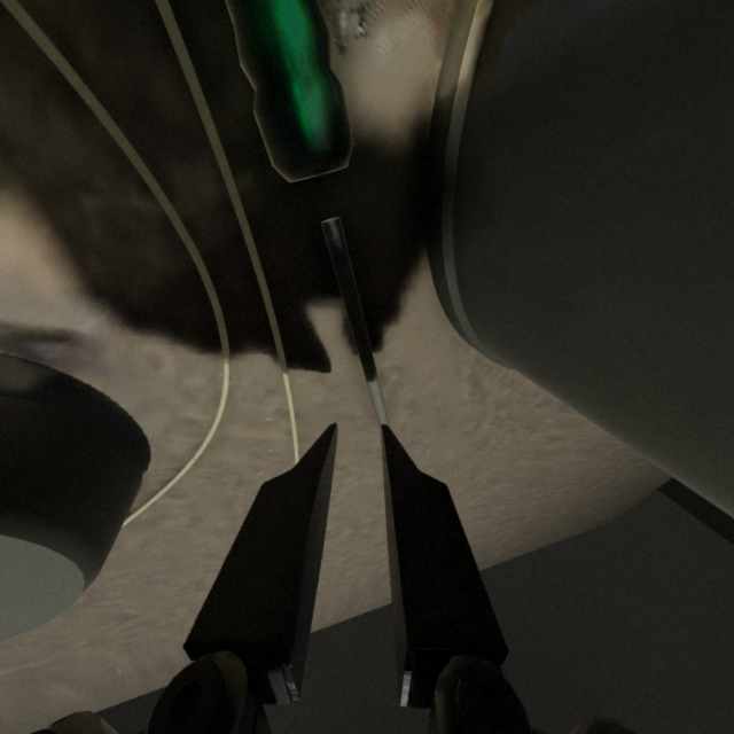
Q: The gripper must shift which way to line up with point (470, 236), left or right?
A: Right.
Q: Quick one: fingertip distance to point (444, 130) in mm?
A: 99 mm.
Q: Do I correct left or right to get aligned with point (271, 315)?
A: Left.
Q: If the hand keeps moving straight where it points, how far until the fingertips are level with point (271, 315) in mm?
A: 15 mm.
